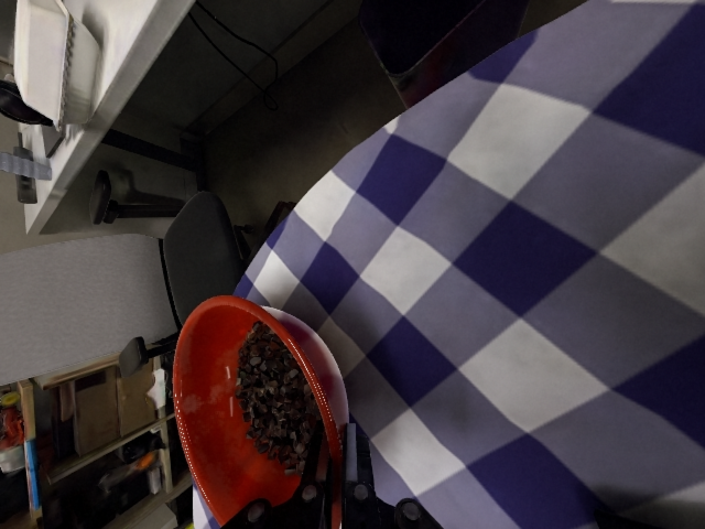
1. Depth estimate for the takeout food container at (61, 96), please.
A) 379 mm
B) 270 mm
A
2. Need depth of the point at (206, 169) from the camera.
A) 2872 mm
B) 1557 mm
B
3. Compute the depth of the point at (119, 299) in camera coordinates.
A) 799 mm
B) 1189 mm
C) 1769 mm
A
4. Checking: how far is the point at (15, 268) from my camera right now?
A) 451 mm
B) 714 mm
B
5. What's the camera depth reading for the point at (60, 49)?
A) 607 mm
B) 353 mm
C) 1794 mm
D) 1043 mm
B
